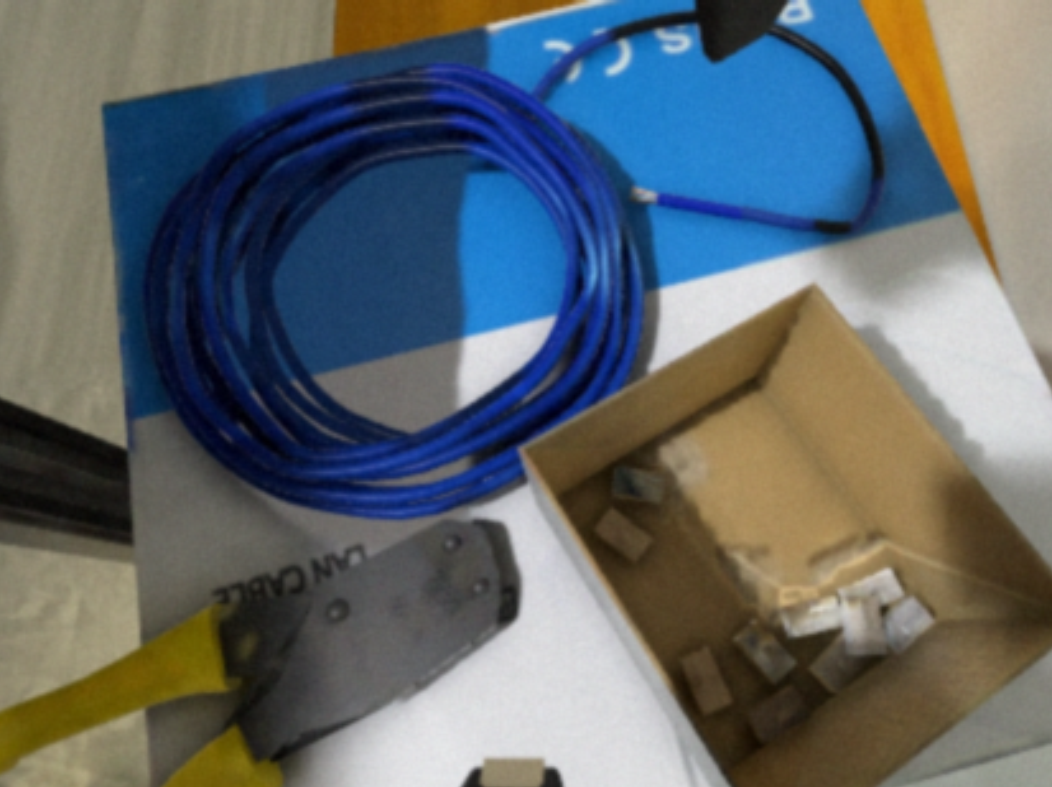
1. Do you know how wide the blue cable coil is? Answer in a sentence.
From the image, the width of the blue cable coil is estimated at 21.2 centimeters.
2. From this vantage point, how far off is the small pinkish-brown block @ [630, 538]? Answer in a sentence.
The camera is separated from the small pinkish-brown block @ [630, 538] by 24.8 centimeters.
